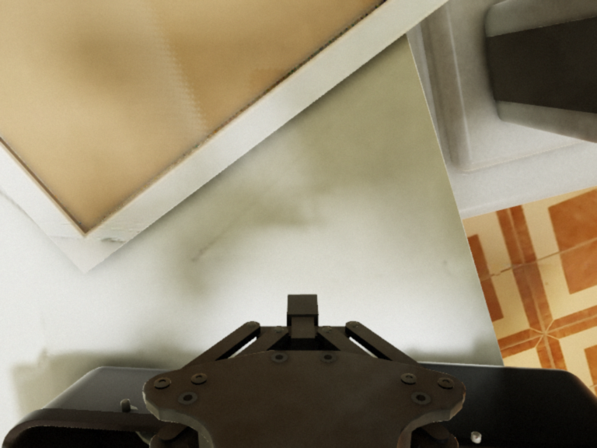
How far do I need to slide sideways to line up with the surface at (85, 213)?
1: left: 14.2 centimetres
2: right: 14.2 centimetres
1
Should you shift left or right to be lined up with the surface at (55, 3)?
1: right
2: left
2
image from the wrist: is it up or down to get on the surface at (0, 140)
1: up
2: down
1
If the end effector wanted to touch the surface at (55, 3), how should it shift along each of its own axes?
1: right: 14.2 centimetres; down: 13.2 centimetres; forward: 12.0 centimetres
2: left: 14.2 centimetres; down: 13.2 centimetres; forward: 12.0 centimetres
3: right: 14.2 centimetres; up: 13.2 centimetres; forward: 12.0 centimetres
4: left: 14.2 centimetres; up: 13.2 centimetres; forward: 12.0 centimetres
4
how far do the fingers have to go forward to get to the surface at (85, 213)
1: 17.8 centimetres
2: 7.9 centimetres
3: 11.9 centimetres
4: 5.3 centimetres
3
